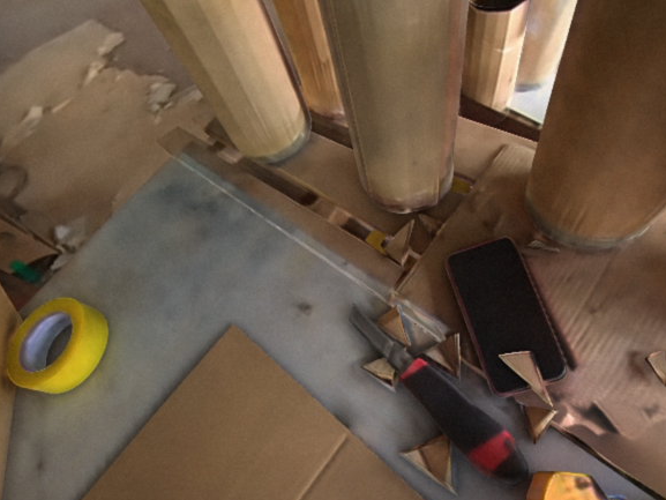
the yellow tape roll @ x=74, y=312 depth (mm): 562
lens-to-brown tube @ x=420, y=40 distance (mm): 311
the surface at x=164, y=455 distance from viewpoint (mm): 465
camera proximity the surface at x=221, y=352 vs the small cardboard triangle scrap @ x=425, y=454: small cardboard triangle scrap @ x=425, y=454
